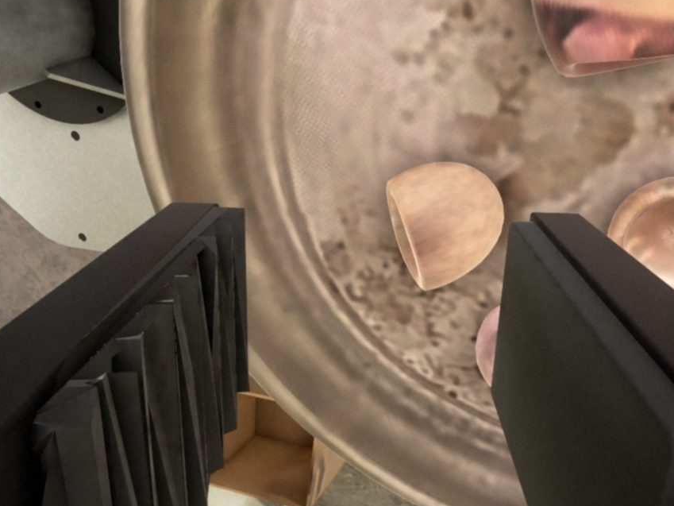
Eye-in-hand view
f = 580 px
1. How far off is point column 214, row 358 from whoever took this picture? Tell me briefly.
It's 0.068 m away.
2. Depth to point column 18, row 40, please. Tell me briefly.
It's about 0.533 m away.
3. How far is point column 114, row 361 from where the picture was taken? Tell me briefly.
About 0.045 m.
4. Say whether point column 23, row 227 is located less than 1 m from the camera that shot this. Answer yes or no.
no
